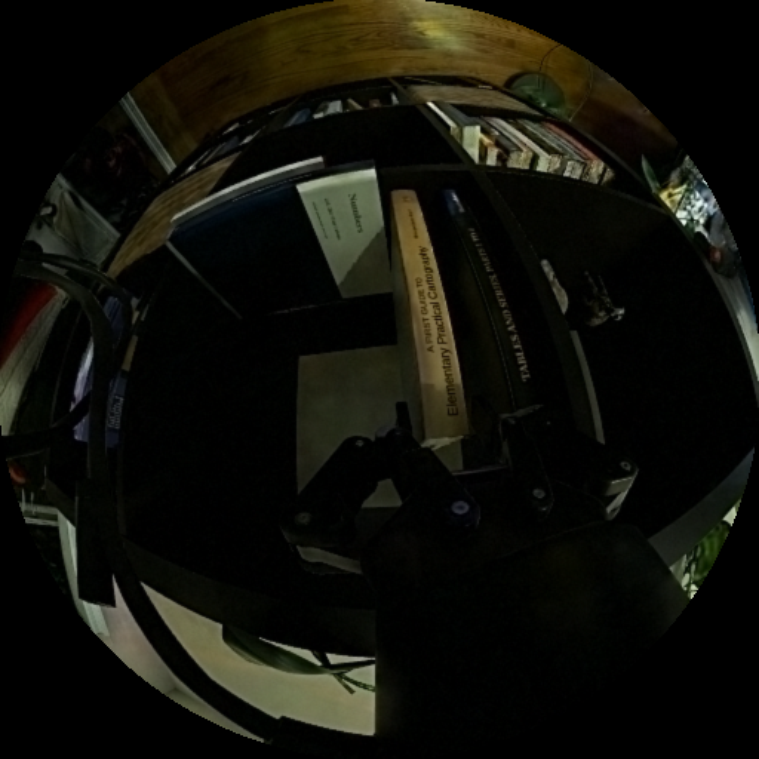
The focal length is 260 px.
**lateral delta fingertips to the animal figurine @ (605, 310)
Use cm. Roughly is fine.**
32 centimetres right

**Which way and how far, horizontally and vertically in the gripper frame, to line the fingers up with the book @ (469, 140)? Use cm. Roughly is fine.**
9 centimetres right, then 32 centimetres up

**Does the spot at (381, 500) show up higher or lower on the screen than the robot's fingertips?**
Lower

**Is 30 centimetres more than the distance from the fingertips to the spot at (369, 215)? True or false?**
True

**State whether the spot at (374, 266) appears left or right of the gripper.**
Left

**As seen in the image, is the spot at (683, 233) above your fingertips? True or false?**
True

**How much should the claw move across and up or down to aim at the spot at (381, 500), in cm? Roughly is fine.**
4 centimetres left, then 31 centimetres down

